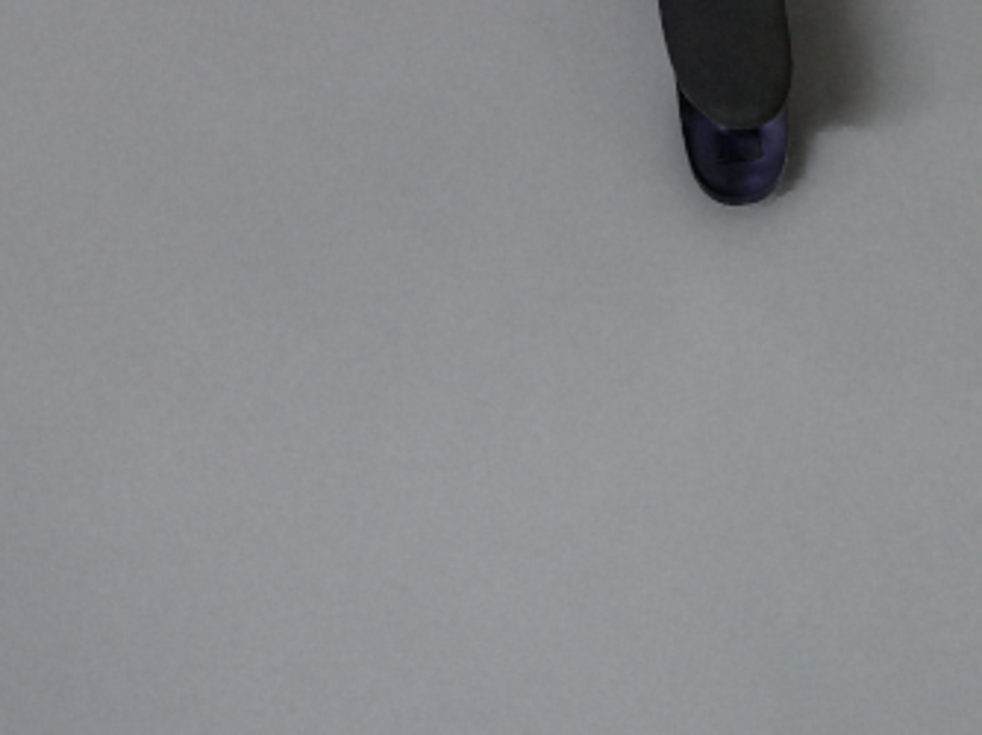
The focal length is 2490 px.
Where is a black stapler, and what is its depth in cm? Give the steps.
Position in the image: (748, 107)
Endpoints: (664, 32), (784, 8)
Span in the image = √((784 − 664)² + (32 − 8)²) = 122 px
True span ≈ 3.8 cm
Distance from the camera = focal length × true span ÷ span in the image = 2490 × 3.8 ÷ 122 = 77.6 cm
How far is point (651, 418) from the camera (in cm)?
79.2
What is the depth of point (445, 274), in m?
0.809
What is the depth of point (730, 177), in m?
0.802
